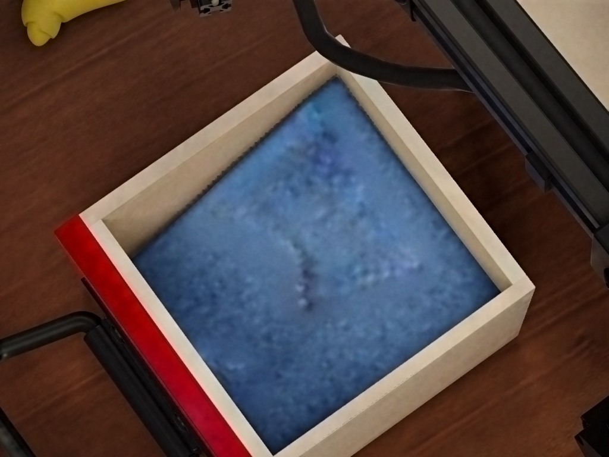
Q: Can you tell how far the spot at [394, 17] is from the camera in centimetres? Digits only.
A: 85.4
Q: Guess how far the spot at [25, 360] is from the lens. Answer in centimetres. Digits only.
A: 82.4
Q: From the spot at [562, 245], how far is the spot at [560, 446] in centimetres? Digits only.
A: 7.8
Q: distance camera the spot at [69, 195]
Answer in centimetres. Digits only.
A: 83.9
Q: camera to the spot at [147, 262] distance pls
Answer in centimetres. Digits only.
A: 80.1
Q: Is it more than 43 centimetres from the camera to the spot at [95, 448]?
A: Yes
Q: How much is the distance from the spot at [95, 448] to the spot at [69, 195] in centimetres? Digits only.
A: 10.0
